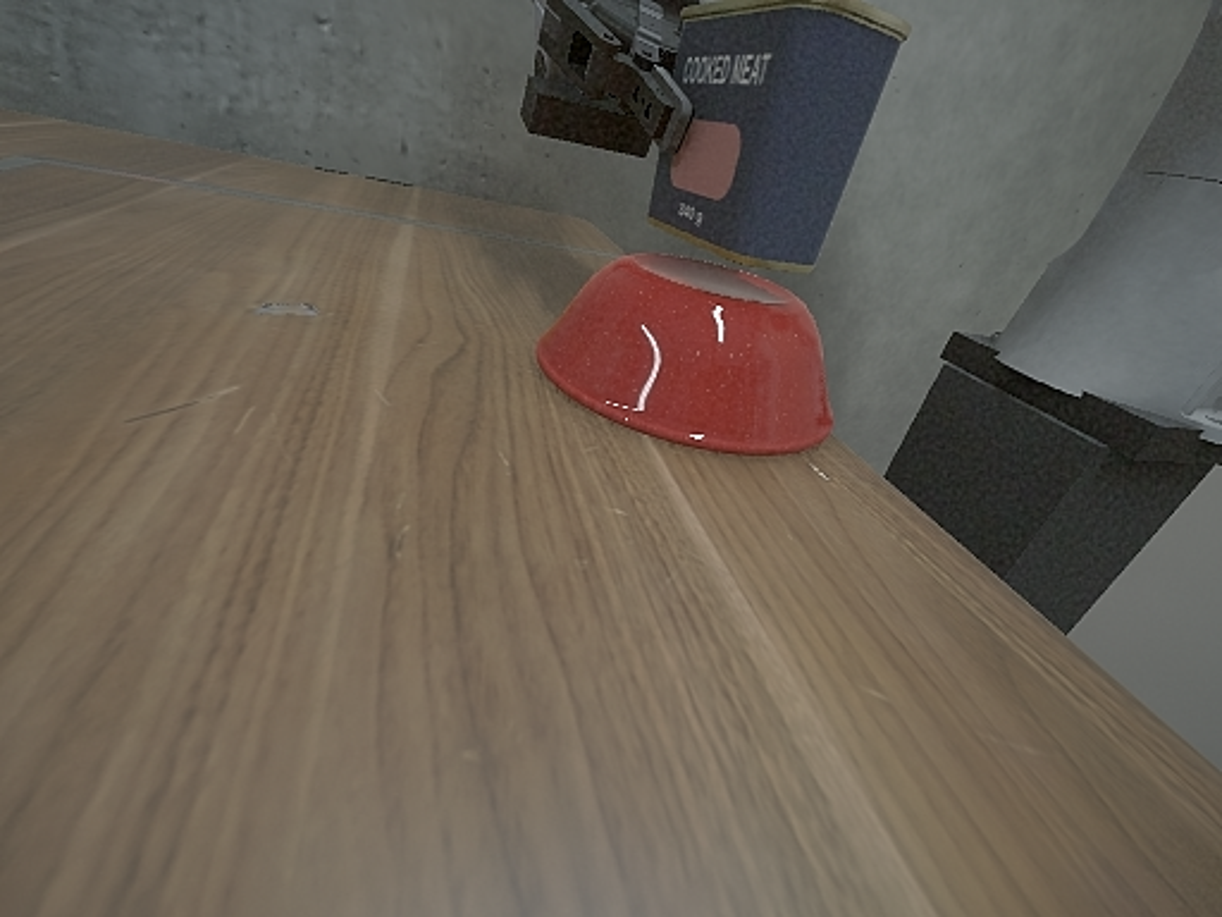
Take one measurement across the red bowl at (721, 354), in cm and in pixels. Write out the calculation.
True size ≈ 13.1 cm
Edge pixels: (558, 319), (825, 386)
Size in pixels = √((825 − 558)² + (386 − 319)²) = 275 px
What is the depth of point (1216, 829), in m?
0.129
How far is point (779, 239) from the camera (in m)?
0.228
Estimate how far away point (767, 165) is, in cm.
21.3
